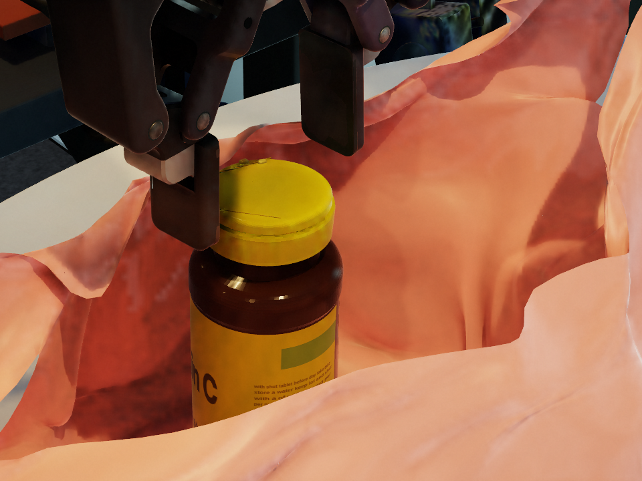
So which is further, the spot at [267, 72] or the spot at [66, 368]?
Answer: The spot at [267, 72].
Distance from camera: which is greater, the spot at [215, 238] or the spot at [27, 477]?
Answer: The spot at [215, 238].
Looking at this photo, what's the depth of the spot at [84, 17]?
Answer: 40.1 centimetres.
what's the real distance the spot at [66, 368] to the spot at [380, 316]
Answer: 13.7 centimetres.
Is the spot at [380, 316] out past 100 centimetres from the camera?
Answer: No.
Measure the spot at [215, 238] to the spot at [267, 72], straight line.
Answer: 119.4 centimetres.
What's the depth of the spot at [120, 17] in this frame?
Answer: 39.3 centimetres.
